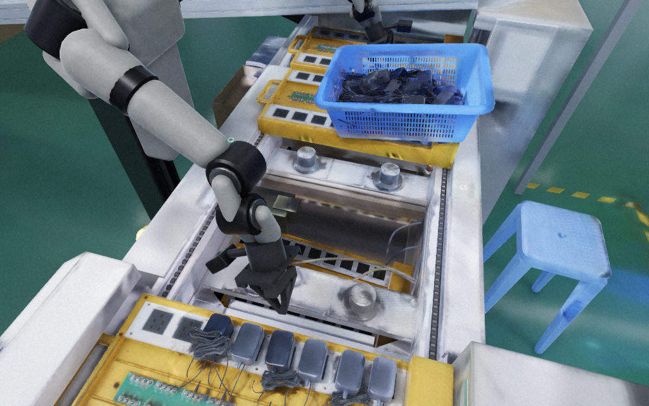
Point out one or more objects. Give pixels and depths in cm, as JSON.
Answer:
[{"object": "blue basket", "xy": [457, 104], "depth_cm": 96.5}, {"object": "metal cylinder", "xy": [305, 157], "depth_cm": 108.1}, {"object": "blue stool", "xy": [565, 233], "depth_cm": 117.7}]

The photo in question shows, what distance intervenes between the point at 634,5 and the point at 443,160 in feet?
3.25

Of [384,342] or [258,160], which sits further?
[384,342]

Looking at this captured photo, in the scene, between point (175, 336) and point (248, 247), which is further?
point (175, 336)

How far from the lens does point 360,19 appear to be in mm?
1068

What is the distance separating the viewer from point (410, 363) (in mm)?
595

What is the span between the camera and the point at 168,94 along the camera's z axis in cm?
46.0

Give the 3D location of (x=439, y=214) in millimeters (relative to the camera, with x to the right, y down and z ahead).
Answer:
(283, 29, 907)

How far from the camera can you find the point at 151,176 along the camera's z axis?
3.729 feet

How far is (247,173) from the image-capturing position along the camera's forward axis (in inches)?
18.38

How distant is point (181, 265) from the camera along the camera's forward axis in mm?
789

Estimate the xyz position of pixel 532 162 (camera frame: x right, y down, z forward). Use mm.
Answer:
(1040, -205, 1845)

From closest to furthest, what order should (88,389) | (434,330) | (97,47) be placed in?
(97,47)
(88,389)
(434,330)

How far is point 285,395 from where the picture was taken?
57.8cm

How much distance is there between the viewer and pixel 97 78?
437mm

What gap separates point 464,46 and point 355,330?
34.64 inches

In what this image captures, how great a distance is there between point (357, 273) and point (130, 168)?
792 millimetres

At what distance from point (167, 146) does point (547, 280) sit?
151.3cm
